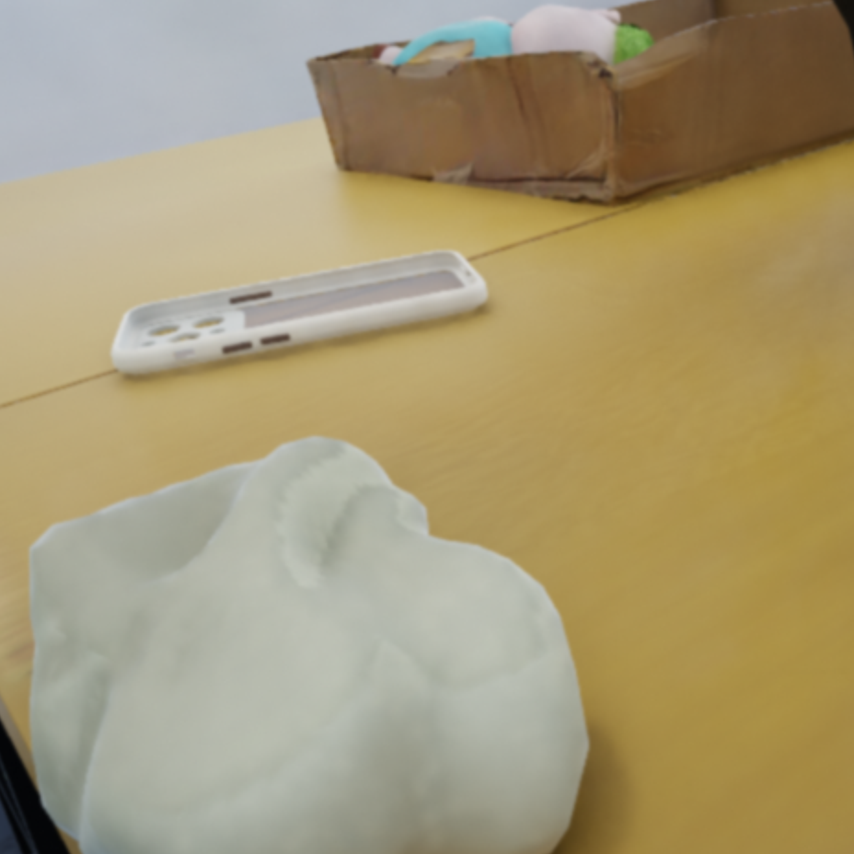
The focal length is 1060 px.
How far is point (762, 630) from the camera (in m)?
0.208
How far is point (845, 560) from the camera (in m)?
0.227
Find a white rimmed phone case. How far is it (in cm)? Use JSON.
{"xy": [284, 319], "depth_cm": 45.3}
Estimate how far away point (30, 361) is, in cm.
45.1
